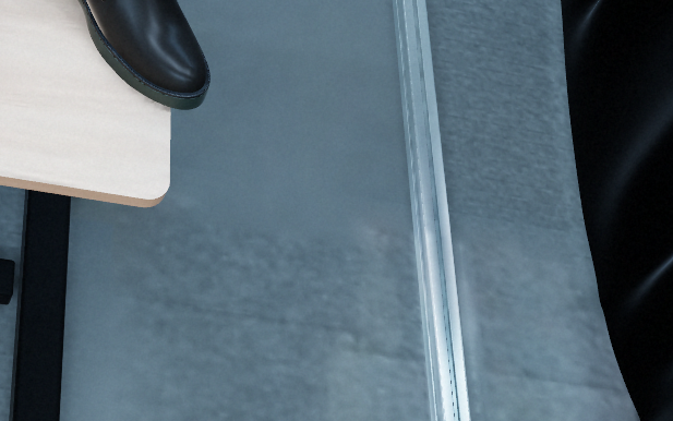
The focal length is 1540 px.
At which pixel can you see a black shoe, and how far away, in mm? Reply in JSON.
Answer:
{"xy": [129, 34], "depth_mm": 1545}

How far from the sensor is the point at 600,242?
2588 millimetres

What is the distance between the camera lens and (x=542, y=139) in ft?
9.109

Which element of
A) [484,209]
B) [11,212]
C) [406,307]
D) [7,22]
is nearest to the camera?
[7,22]

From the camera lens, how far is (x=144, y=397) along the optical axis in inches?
87.27

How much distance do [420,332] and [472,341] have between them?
0.299ft

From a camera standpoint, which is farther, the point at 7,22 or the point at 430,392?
the point at 430,392

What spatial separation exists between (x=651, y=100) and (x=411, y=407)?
64.3 cm

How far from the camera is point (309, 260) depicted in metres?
2.452

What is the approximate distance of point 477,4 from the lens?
2.901m

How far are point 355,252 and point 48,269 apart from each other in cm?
52.3

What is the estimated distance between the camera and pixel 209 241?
94.57 inches

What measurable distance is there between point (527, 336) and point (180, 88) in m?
1.134

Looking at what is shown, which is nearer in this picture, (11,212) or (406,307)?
(11,212)

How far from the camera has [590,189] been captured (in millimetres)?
2648

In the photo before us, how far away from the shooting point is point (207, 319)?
7.630 ft

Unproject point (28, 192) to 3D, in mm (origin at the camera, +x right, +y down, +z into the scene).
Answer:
(-460, -27, 2289)

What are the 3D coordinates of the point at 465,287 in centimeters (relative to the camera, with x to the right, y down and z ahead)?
(21.1, 12.6, 253.5)
